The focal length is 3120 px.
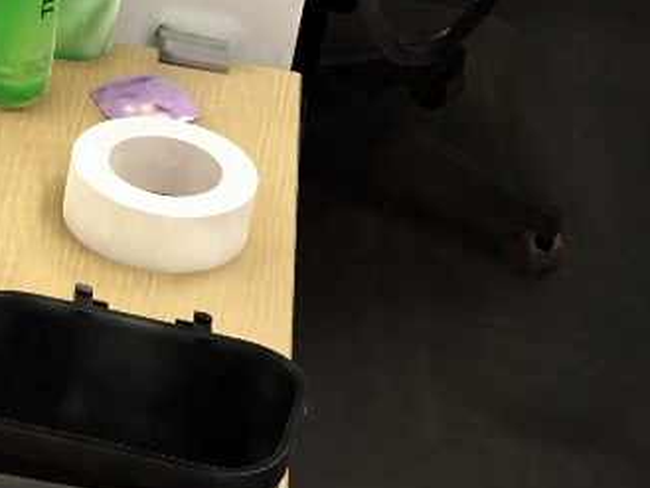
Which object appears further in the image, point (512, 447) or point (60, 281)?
point (512, 447)

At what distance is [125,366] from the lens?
1.609m

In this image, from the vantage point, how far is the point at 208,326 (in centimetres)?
159.9

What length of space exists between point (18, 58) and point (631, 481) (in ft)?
4.306

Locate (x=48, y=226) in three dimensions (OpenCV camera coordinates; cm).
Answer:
(-19.5, -1.3, 219.9)

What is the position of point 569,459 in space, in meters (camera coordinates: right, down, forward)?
(0.269, 0.236, 3.430)

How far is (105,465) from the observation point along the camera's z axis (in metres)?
1.493

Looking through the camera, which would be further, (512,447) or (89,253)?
(512,447)

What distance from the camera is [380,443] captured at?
11.081ft

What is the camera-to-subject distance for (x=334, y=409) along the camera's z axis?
11.202 ft

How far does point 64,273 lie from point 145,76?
29.0 centimetres

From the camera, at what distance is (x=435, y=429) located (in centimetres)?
342.3

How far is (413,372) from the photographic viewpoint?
351.3cm

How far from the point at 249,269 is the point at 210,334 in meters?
0.607

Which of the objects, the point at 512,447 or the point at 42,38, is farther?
the point at 512,447

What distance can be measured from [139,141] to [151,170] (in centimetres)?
2.9

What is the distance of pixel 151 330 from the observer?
1.597 meters
